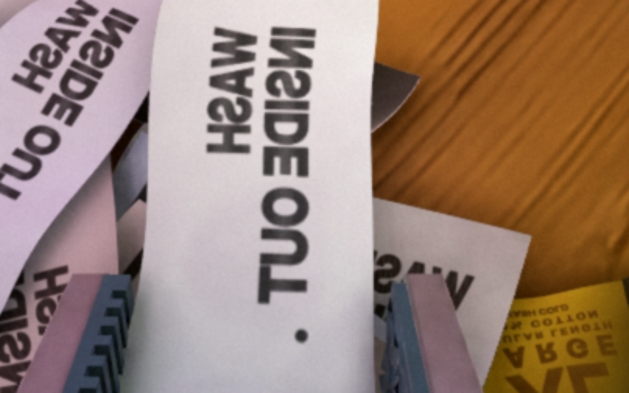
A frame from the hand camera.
How far is the surface at [530, 164] from the white tag located at [295, 334]? No need to be exact.

4 inches

which is nearer, the white tag located at [295, 334] or the surface at [408, 261]

the white tag located at [295, 334]

The surface at [242, 3] closer than 10 inches to the lens?

yes

Roughly how far is the surface at [371, 35] from the surface at [408, 261] in the actual scene? No need to be exact.

2 inches

how much behind the surface at [178, 41] is the surface at [492, 173]
No need to be exact.

2 inches

Quick sanity check: the surface at [530, 164] more than 20 inches out from the camera?

no

Next, the distance between the surface at [178, 41] and the surface at [492, 173]. No need to be exact.

3 inches

